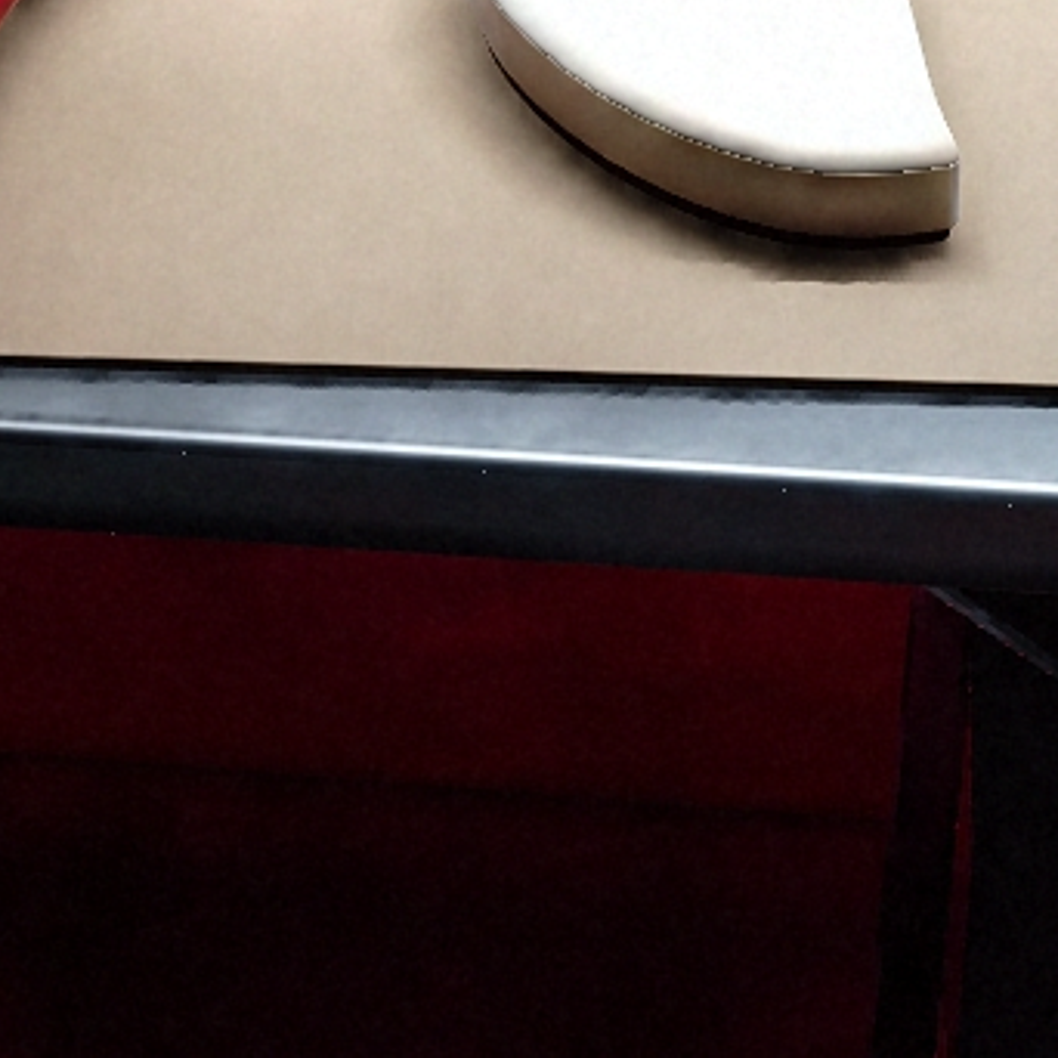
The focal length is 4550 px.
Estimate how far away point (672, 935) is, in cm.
138.4
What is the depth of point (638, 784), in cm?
141.0
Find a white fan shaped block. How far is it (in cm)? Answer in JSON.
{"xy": [759, 112], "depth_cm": 51.4}
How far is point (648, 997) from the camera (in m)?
1.37
